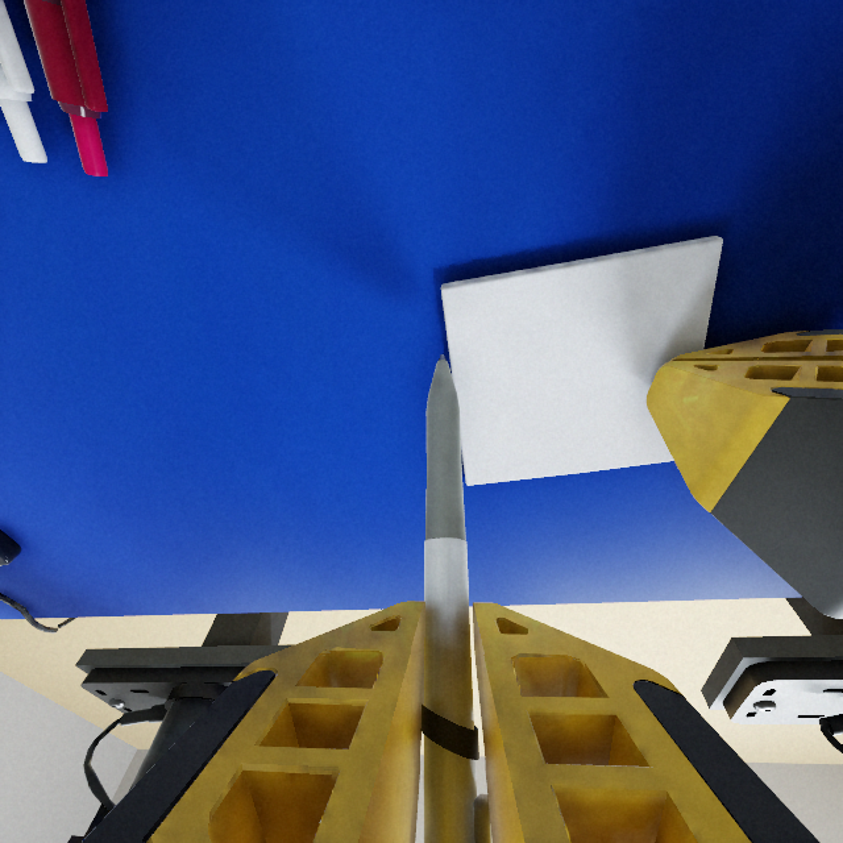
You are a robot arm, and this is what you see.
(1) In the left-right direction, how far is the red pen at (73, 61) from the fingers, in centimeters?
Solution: left: 8.3 centimeters
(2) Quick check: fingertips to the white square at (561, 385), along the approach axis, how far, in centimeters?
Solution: 6.3 centimeters
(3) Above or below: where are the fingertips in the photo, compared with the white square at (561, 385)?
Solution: below
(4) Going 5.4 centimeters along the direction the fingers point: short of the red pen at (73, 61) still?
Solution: no
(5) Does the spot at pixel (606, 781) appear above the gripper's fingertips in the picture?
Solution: no
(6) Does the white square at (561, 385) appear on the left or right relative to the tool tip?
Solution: right
